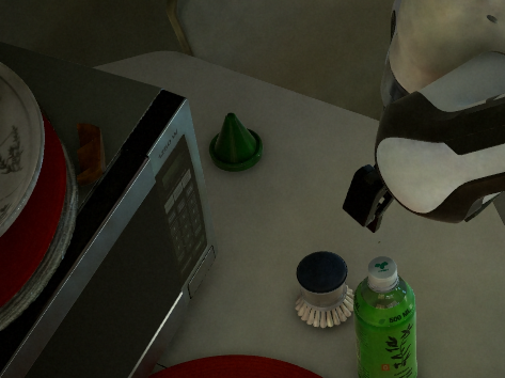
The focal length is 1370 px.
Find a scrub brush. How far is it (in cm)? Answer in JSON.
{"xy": [335, 303], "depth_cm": 158.2}
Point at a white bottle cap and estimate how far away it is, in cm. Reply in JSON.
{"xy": [385, 270], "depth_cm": 139.5}
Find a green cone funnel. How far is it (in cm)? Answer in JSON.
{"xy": [242, 154], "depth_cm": 175.7}
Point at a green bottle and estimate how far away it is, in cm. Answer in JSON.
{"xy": [380, 355], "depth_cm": 146.6}
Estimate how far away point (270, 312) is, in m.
1.623
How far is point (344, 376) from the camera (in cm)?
156.2
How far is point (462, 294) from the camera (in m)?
1.625
